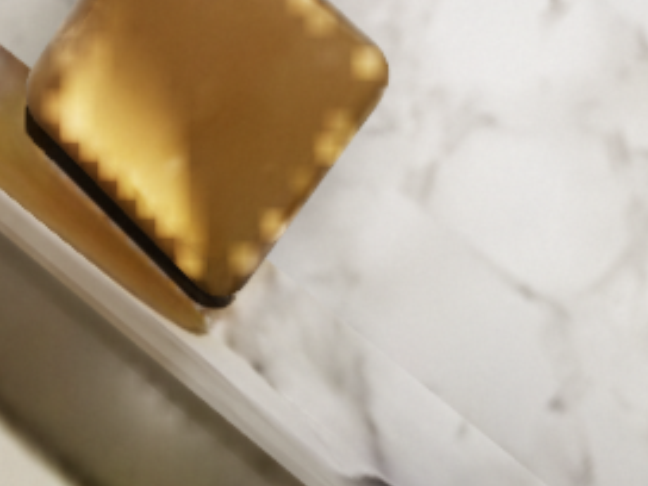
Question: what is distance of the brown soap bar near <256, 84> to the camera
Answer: About 0.148 m

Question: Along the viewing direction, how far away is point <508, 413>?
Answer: About 0.160 m

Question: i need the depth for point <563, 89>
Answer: About 0.163 m

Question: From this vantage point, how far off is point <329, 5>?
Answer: About 0.151 m

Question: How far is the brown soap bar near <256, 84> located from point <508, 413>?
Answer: About 0.059 m

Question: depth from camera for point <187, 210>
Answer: About 0.147 m

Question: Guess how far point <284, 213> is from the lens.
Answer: About 0.149 m

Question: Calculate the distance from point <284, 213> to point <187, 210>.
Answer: About 0.013 m

